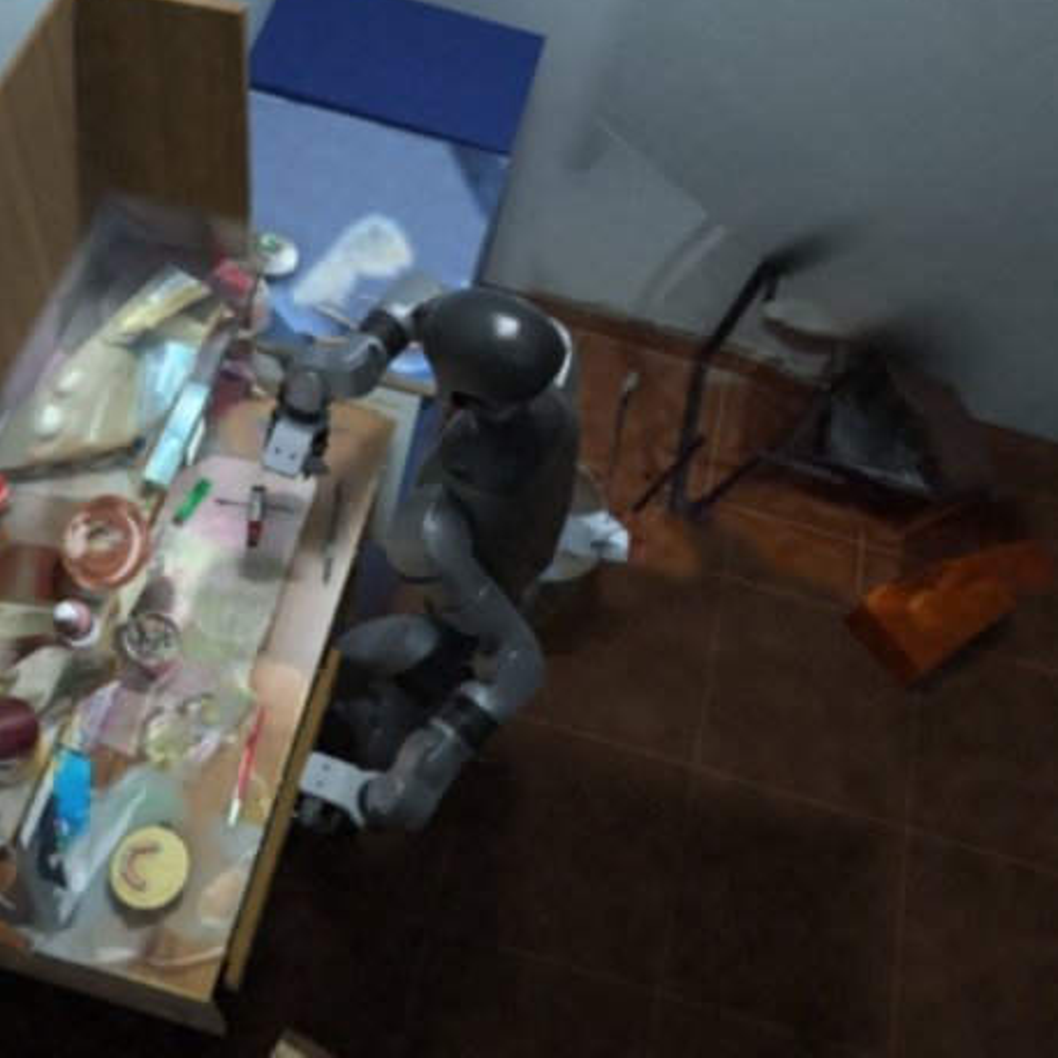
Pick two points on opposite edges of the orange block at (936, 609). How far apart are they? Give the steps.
Actual size ≈ 17.9 cm
Edges: (907, 570), (961, 643)
Apparent size = √((961 - 907)² + (643 - 570)²) = 91 px
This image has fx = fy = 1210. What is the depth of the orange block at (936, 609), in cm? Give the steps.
Distance from the camera = focal length · actual size / apparent size = 1210 · 17.9 / 91 = 238.0 cm
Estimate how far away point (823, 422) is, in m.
2.51
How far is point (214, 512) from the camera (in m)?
1.62
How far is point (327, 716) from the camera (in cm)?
191.9
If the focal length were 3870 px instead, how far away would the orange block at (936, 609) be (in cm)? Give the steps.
Distance from the camera = focal length · actual size / apparent size = 3870 · 17.9 / 91 = 761.2 cm
